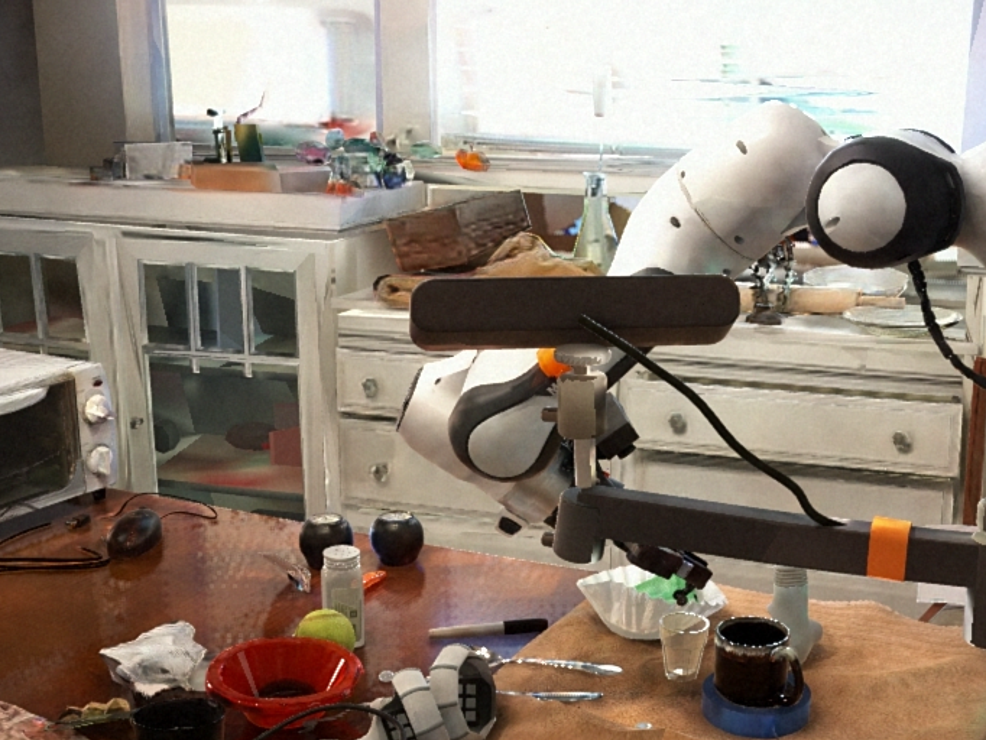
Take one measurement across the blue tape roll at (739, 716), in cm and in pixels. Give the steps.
Actual size ≈ 10.6 cm
Edges: (701, 701), (809, 713)
Apparent size = sqrt((809 - 701)^2 + (713 - 701)^2) = 109 px
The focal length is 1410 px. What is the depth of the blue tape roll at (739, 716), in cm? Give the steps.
Distance = focal length * actual size / apparent size = 1410 * 10.6 / 109 = 137.1 cm
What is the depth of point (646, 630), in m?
1.56
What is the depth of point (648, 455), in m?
2.94
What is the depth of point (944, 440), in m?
2.70
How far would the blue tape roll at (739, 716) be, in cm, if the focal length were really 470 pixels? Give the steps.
Distance = focal length * actual size / apparent size = 470 * 10.6 / 109 = 45.7 cm
